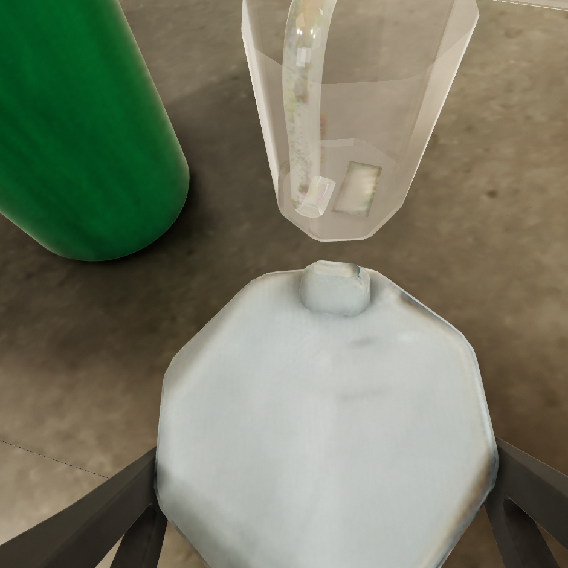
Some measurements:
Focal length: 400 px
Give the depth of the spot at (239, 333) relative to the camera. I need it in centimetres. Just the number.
10.9
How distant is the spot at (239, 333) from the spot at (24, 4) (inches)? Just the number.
4.4
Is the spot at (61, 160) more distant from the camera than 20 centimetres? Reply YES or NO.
NO
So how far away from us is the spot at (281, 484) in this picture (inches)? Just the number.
3.6
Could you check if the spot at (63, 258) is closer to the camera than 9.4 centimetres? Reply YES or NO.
NO
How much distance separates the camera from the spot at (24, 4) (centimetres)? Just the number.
11.7
